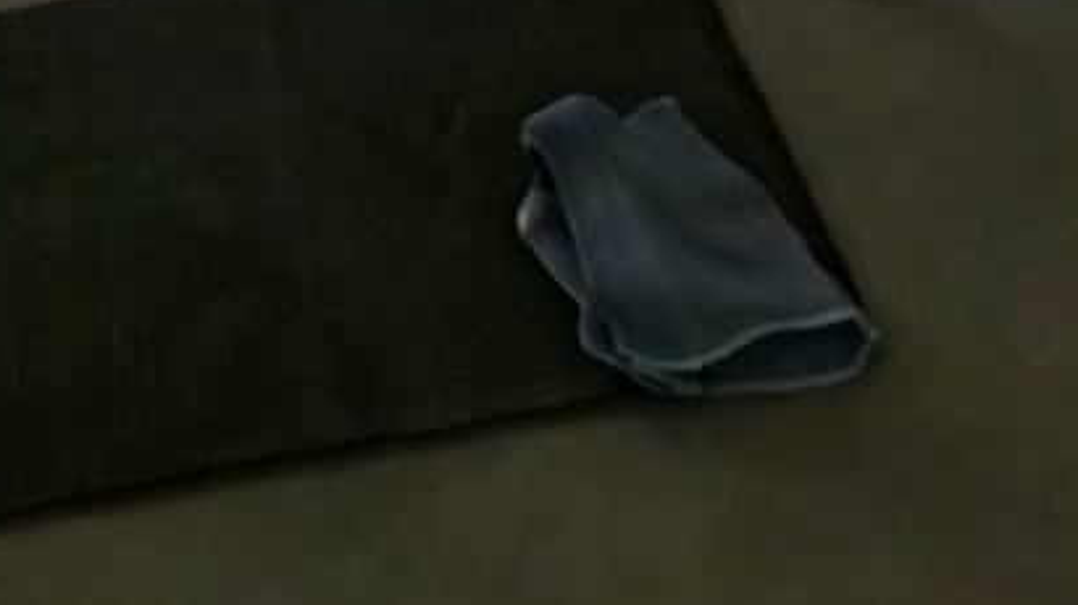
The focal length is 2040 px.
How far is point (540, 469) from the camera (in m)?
0.774
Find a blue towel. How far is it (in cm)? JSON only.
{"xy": [742, 309], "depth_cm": 77.6}
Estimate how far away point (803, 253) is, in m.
0.810
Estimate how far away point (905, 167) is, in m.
0.892
